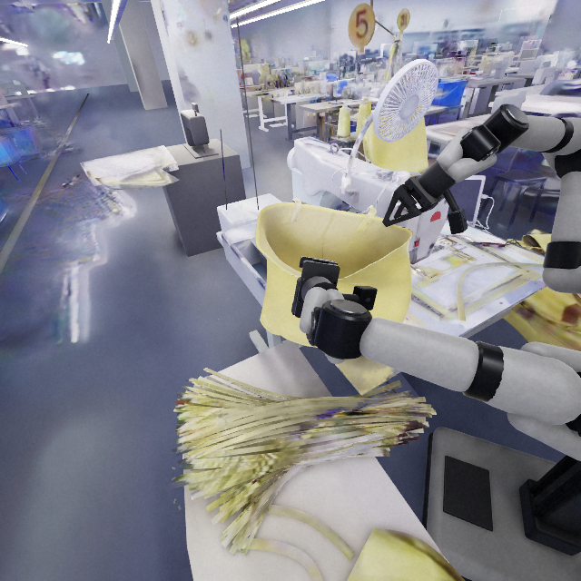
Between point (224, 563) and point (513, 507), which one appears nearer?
point (224, 563)

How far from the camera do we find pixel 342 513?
0.771 meters

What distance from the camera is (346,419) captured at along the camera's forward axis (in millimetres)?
896

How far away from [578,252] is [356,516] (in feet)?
2.631

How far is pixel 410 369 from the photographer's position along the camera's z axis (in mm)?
351

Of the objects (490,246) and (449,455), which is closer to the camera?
(490,246)

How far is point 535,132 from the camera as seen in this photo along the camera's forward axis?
22.43 inches

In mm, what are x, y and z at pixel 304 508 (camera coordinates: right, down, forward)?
(36, 555, 784)

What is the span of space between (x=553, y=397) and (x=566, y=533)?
105.6 cm

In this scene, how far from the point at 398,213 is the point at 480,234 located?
2.112 feet

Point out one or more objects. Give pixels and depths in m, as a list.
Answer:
- white desk fan (412, 98): 0.803 m
- pale yellow strap (295, 554): 0.712 m
- pale yellow strip (458, 302): 0.851 m

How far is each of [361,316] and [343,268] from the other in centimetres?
44.3

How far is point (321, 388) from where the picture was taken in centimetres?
105.6

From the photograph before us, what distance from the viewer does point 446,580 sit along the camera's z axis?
25.52 inches

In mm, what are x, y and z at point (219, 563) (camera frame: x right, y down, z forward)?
(-164, 629, 710)

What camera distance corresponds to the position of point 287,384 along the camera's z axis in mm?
1075

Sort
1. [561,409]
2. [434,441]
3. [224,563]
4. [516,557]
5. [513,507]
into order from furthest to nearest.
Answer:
[434,441]
[513,507]
[516,557]
[224,563]
[561,409]

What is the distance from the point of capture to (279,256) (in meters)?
0.836
